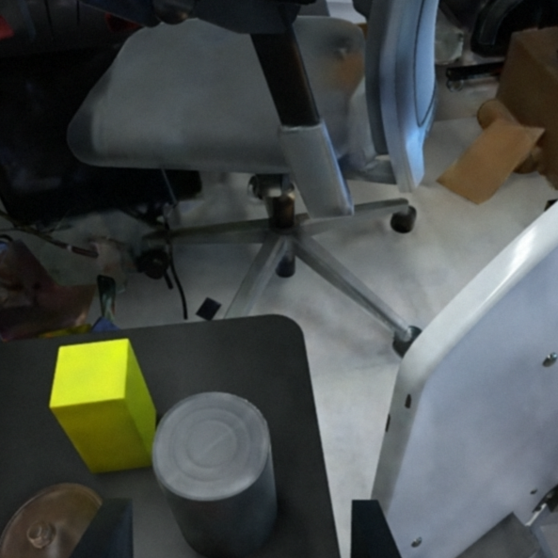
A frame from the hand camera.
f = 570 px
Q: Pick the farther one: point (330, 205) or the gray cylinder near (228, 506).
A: point (330, 205)
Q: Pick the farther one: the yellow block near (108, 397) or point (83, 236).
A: point (83, 236)
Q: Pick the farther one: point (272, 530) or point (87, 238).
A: point (87, 238)
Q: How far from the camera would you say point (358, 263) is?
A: around 4.5 feet
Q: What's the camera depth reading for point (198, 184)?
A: around 4.8 feet
